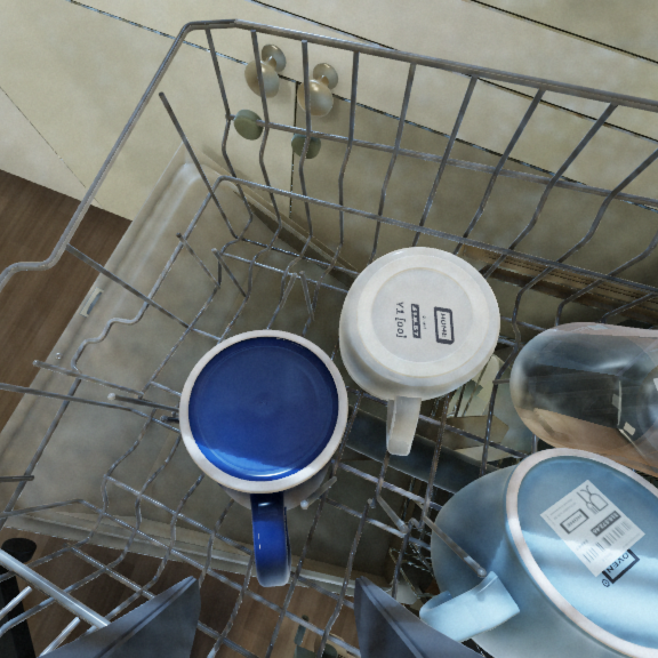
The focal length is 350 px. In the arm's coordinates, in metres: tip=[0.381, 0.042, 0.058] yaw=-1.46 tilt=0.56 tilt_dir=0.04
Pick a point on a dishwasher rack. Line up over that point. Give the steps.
Dishwasher rack: pixel (449, 464)
Going straight down, the gripper lands at: (277, 523)
Offset right in the picture: about 0.138 m
Offset up in the picture: about 0.009 m
Picture right, in the arm's axes = (cos(yaw), sin(yaw)) = (cos(-1.46), sin(-1.46)) = (0.111, -0.994)
Picture up, in the arm's axes = (-sin(yaw), cos(yaw)) = (0.994, 0.111)
Move = offset right * picture right + offset up * picture up = 0.138 * (0.111, -0.994) + 0.009 * (0.994, 0.111) = (0.024, -0.136) m
Target = tip + move = (0.381, 0.042) + (0.024, -0.136) = (0.405, -0.094) m
Distance to move = sqrt(0.024^2 + (-0.136)^2) = 0.138 m
Lined up before the move (within 0.02 m)? 0.138 >= 0.02, so no
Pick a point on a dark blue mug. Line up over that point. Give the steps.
Dark blue mug: pixel (275, 390)
Going straight down, the gripper lands at: (277, 523)
Offset right in the picture: about -0.002 m
Offset up in the picture: about 0.060 m
Picture right, in the arm's axes = (cos(yaw), sin(yaw)) = (cos(-1.46), sin(-1.46)) = (0.111, -0.994)
Picture up, in the arm's axes = (-sin(yaw), cos(yaw)) = (0.994, 0.111)
Move = offset right * picture right + offset up * picture up = -0.002 * (0.111, -0.994) + 0.060 * (0.994, 0.111) = (0.059, 0.009) m
Target = tip + move = (0.381, 0.042) + (0.059, 0.009) = (0.440, 0.051) m
Distance to move = sqrt(0.059^2 + 0.009^2) = 0.060 m
Lined up before the move (within 0.02 m)? 0.060 >= 0.02, so no
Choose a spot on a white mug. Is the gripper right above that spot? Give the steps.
White mug: pixel (415, 355)
Going straight down, the gripper lands at: (277, 523)
Offset right in the picture: about 0.074 m
Offset up in the picture: about 0.078 m
Picture right, in the arm's axes = (cos(yaw), sin(yaw)) = (cos(-1.46), sin(-1.46)) = (0.111, -0.994)
Picture up, in the arm's axes = (-sin(yaw), cos(yaw)) = (0.994, 0.111)
Move = offset right * picture right + offset up * picture up = 0.074 * (0.111, -0.994) + 0.078 * (0.994, 0.111) = (0.086, -0.065) m
Target = tip + move = (0.381, 0.042) + (0.086, -0.065) = (0.467, -0.023) m
Distance to move = sqrt(0.086^2 + (-0.065)^2) = 0.108 m
Lined up (within 0.02 m)? 0.108 >= 0.02, so no
